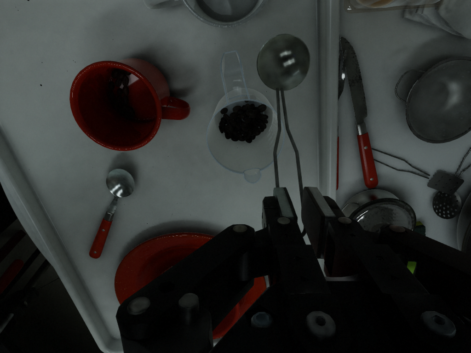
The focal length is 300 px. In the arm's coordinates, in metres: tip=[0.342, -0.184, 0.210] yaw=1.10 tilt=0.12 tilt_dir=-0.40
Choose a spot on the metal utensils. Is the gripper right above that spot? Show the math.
Metal utensils: at (449, 183)
Where the gripper would land: (260, 101)
Offset right in the picture ≈ 0.278 m
Offset up in the picture ≈ -0.120 m
Picture right, in the arm's axes = (cos(yaw), sin(yaw)) = (cos(1.10), sin(1.10)) = (0.454, 0.891)
Picture up, in the arm's axes = (-sin(yaw), cos(yaw)) = (-0.891, 0.454)
Move = offset right × picture right + offset up × picture up = 0.278 × (0.454, 0.891) + (-0.120) × (-0.891, 0.454) = (0.233, 0.193) m
New position = tip + move = (0.342, -0.184) + (0.233, 0.193) = (0.575, 0.009) m
Distance to move = √(0.233² + 0.193²) = 0.303 m
Lined up (within 0.02 m)? 0.303 ≥ 0.02, so no
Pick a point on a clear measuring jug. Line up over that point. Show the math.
Clear measuring jug: at (233, 86)
Where the gripper would land: (260, 101)
Offset right in the picture ≈ -0.034 m
Offset up in the picture ≈ 0.033 m
Picture right, in the arm's axes = (cos(yaw), sin(yaw)) = (cos(1.10), sin(1.10)) = (0.454, 0.891)
Picture up, in the arm's axes = (-sin(yaw), cos(yaw)) = (-0.891, 0.454)
Move = offset right × picture right + offset up × picture up = -0.034 × (0.454, 0.891) + 0.033 × (-0.891, 0.454) = (-0.045, -0.015) m
New position = tip + move = (0.342, -0.184) + (-0.045, -0.015) = (0.297, -0.199) m
Distance to move = √((-0.045)² + (-0.015)²) = 0.047 m
Lined up before the move (within 0.02 m)? 0.047 ≥ 0.02, so no
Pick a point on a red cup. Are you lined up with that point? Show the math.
Red cup: at (149, 97)
Where the gripper would land: (260, 101)
Offset right in the picture ≈ -0.140 m
Offset up in the picture ≈ 0.007 m
Picture right, in the arm's axes = (cos(yaw), sin(yaw)) = (cos(1.10), sin(1.10)) = (0.454, 0.891)
Picture up, in the arm's axes = (-sin(yaw), cos(yaw)) = (-0.891, 0.454)
Move = offset right × picture right + offset up × picture up = -0.140 × (0.454, 0.891) + 0.007 × (-0.891, 0.454) = (-0.070, -0.122) m
New position = tip + move = (0.342, -0.184) + (-0.070, -0.122) = (0.272, -0.306) m
Distance to move = √((-0.070)² + (-0.122)²) = 0.141 m
Lined up (within 0.02 m)? 0.141 ≥ 0.02, so no
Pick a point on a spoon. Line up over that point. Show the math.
Spoon: at (121, 183)
Where the gripper would land: (260, 101)
Offset right in the picture ≈ -0.197 m
Offset up in the picture ≈ -0.117 m
Picture right, in the arm's axes = (cos(yaw), sin(yaw)) = (cos(1.10), sin(1.10)) = (0.454, 0.891)
Picture up, in the arm's axes = (-sin(yaw), cos(yaw)) = (-0.891, 0.454)
Move = offset right × picture right + offset up × picture up = -0.197 × (0.454, 0.891) + (-0.117) × (-0.891, 0.454) = (0.015, -0.229) m
New position = tip + move = (0.342, -0.184) + (0.015, -0.229) = (0.357, -0.413) m
Distance to move = √(0.015² + (-0.229)²) = 0.229 m
Lined up before the move (within 0.02 m)? 0.229 ≥ 0.02, so no
